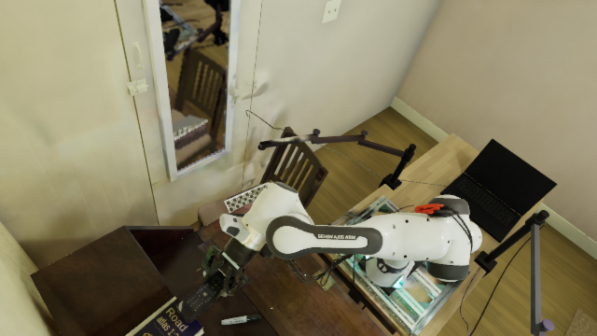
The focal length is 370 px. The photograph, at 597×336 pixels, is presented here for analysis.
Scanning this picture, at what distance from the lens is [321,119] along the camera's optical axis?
8.908 ft

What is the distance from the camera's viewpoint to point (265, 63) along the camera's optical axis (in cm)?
184.0

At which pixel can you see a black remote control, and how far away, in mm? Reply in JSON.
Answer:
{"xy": [201, 298], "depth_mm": 961}

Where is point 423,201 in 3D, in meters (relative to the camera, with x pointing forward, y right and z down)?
(1.888, 0.634, 0.169)

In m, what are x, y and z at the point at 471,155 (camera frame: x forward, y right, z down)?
(2.180, 1.018, -0.074)

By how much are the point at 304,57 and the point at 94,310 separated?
1.551 m

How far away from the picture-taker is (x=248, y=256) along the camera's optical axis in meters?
0.945

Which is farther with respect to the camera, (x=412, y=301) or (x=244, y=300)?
(x=412, y=301)

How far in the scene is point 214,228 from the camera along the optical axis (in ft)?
4.991

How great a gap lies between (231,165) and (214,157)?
0.245 metres

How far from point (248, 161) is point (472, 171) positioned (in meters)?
1.315

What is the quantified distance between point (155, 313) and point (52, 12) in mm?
883

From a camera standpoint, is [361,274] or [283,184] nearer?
[283,184]

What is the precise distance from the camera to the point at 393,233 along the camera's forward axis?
2.785ft

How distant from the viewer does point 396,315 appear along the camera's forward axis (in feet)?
4.748

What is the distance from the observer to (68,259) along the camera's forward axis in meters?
1.073

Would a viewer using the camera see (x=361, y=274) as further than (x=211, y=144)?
No

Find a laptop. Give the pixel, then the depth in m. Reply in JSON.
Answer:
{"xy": [490, 216], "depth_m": 1.874}

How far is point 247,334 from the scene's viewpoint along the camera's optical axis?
1.270 m

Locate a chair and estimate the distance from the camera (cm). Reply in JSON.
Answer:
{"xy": [305, 195], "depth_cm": 183.9}
